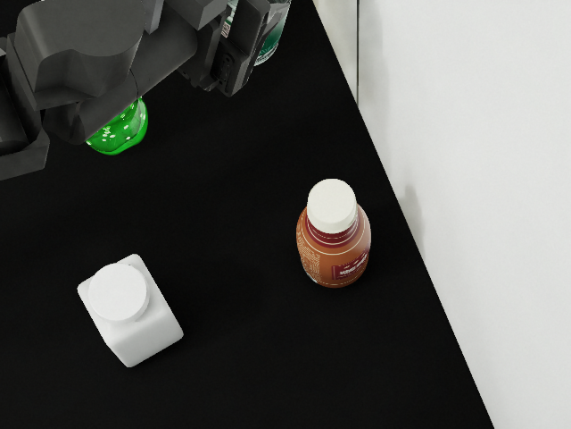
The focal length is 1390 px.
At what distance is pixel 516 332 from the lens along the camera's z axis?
89.6cm

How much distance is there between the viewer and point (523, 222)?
2.494 feet

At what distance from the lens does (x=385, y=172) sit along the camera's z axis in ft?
3.947

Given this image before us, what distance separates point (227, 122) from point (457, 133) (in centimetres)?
40.8

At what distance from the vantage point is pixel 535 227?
0.736 m

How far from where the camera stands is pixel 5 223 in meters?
1.204

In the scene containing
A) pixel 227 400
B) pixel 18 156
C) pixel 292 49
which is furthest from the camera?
pixel 292 49

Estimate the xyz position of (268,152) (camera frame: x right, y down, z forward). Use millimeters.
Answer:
(-15, -54, 1211)

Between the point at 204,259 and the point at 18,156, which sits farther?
the point at 204,259

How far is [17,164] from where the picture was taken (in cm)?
86.3

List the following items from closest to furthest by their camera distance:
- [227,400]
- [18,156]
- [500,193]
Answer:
[500,193] < [18,156] < [227,400]

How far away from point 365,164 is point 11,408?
36.4 centimetres

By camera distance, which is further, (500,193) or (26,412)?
(26,412)

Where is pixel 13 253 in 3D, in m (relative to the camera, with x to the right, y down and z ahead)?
(-0.234, 0.033, 1.196)

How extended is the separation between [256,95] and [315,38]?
74 mm

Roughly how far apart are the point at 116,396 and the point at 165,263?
120mm

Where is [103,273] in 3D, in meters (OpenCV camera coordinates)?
(-0.139, 0.045, 1.060)

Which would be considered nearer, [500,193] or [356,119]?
[500,193]

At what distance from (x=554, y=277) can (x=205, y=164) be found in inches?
20.68

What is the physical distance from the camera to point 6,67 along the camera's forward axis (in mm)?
882

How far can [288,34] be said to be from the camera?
1.242 m

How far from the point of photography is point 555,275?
2.406ft

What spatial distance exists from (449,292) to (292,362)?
0.486ft
